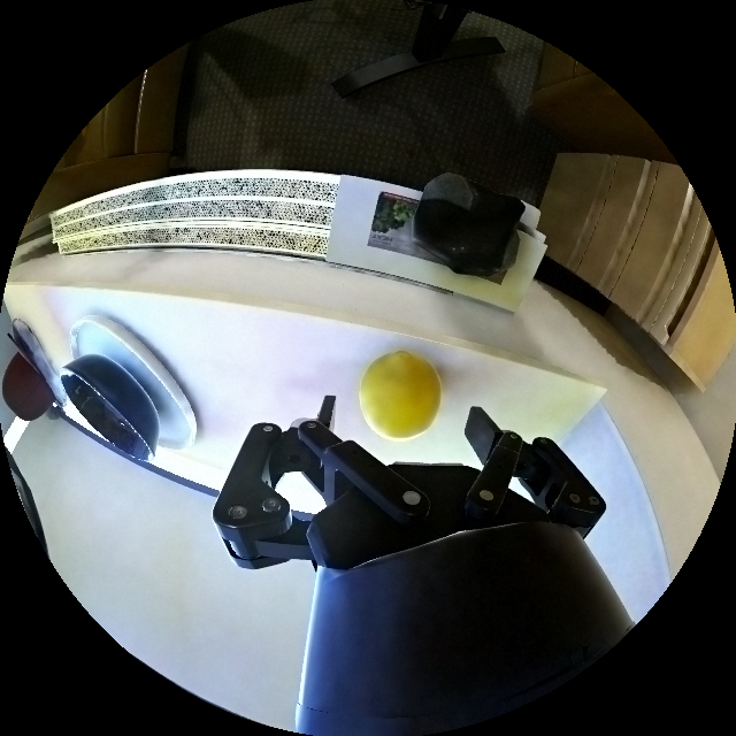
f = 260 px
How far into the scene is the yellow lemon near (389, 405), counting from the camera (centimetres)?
~16.9 centimetres
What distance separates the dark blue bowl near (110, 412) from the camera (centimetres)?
~26.5 centimetres
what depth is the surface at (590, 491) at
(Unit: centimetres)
~6.7 centimetres
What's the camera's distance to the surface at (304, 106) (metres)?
~0.516 metres
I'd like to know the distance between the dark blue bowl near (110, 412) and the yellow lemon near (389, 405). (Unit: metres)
~0.449 metres
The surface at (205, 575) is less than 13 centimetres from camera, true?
no
